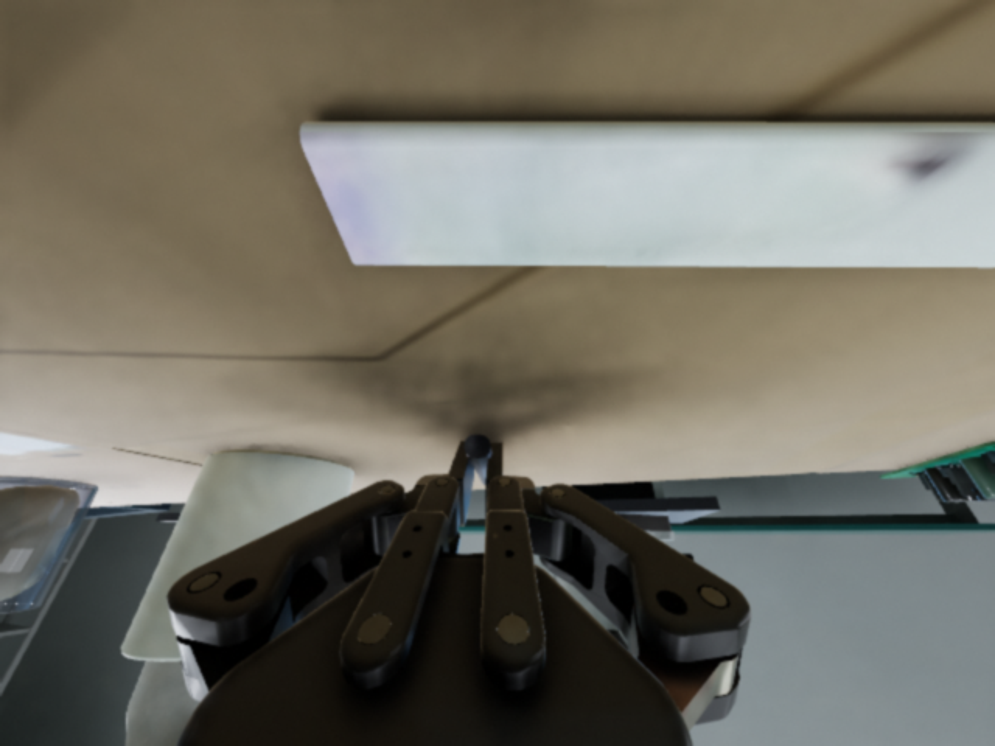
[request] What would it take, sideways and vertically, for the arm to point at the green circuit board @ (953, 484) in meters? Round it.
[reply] right: 0.26, down: 0.02
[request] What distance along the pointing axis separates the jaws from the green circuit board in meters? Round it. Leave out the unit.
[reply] 0.02
